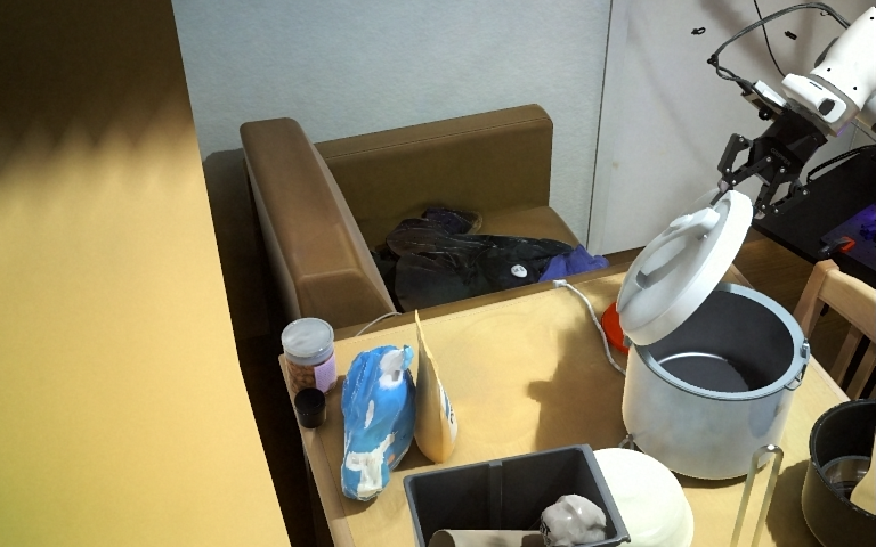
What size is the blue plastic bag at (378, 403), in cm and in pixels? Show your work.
Real size ~ 23.5 cm
Edges: (378, 347), (378, 494)
Apparent size = 494 - 347 = 147 px
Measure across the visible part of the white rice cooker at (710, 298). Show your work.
Real size ~ 43.6 cm
Edges: (705, 193), (721, 478)
Apparent size = sqrt((721 - 705)**2 + (478 - 193)**2) = 285 px
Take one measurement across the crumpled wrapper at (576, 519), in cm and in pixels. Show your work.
Real size ~ 7.3 cm
Edges: (540, 524), (605, 516)
Apparent size = sqrt((605 - 540)**2 + (524 - 516)**2) = 65 px
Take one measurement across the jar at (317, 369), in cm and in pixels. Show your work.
Real size ~ 8.2 cm
Edges: (287, 373), (336, 367)
Apparent size = sqrt((336 - 287)**2 + (373 - 367)**2) = 49 px
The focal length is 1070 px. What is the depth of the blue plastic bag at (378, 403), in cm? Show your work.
Distance = focal length * real size / apparent size = 1070 * 23.5 / 147 = 171.1 cm
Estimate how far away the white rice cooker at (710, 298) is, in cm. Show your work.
Distance = focal length * real size / apparent size = 1070 * 43.6 / 285 = 163.7 cm
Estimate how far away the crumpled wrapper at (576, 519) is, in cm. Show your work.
Distance = focal length * real size / apparent size = 1070 * 7.3 / 65 = 120.2 cm
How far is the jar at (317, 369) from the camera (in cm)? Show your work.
Distance = focal length * real size / apparent size = 1070 * 8.2 / 49 = 179.1 cm
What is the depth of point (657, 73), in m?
2.93
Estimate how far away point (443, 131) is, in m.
2.60
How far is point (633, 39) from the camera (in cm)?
283.6
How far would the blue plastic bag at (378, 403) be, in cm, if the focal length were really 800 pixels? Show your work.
Distance = focal length * real size / apparent size = 800 * 23.5 / 147 = 127.9 cm
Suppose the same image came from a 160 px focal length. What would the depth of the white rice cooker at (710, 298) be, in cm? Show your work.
Distance = focal length * real size / apparent size = 160 * 43.6 / 285 = 24.5 cm
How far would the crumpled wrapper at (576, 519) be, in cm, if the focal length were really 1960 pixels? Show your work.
Distance = focal length * real size / apparent size = 1960 * 7.3 / 65 = 220.1 cm
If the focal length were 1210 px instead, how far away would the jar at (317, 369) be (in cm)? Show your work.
Distance = focal length * real size / apparent size = 1210 * 8.2 / 49 = 202.5 cm
